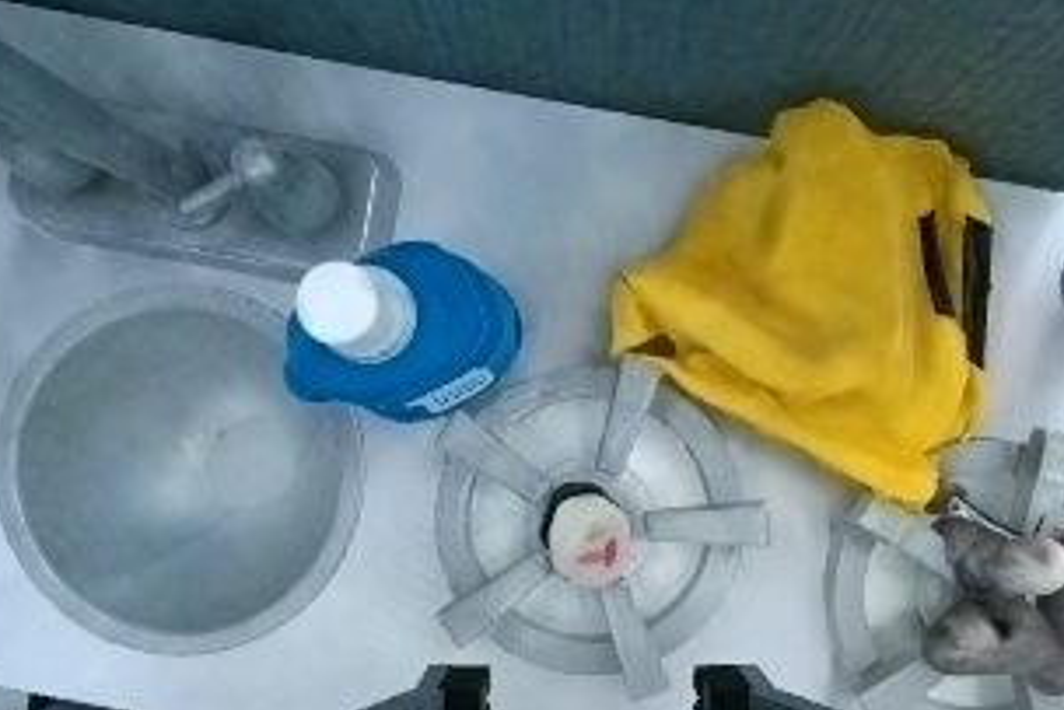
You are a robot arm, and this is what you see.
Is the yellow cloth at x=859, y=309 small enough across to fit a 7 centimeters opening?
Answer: No
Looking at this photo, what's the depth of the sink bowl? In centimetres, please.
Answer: 32.0 centimeters
